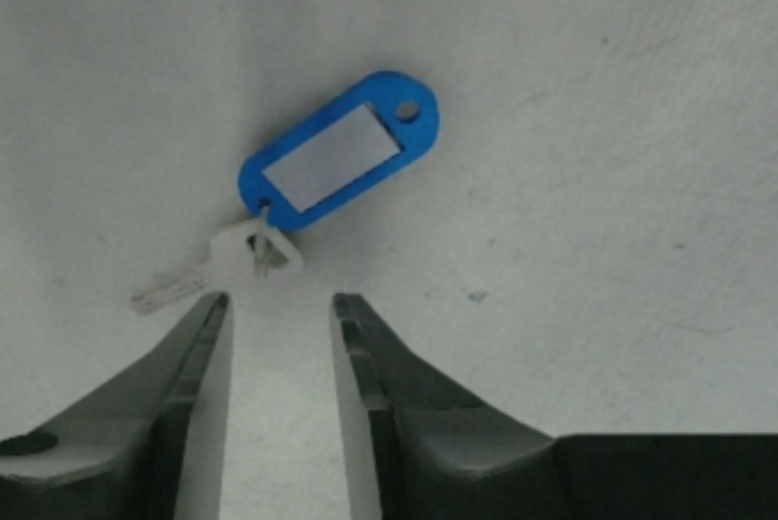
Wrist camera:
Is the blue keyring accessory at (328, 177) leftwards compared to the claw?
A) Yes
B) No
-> B)
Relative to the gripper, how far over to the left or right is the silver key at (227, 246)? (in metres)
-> 0.013 m left.
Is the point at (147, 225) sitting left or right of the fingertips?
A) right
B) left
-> B)
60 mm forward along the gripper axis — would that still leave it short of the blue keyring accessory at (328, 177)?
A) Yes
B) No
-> B)
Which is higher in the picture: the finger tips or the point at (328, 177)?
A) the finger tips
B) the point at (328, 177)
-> B)
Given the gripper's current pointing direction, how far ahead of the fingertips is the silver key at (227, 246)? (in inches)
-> 1.0 in.
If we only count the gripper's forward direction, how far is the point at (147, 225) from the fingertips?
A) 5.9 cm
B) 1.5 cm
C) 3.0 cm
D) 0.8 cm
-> C)
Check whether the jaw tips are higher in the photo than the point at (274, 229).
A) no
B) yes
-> A)
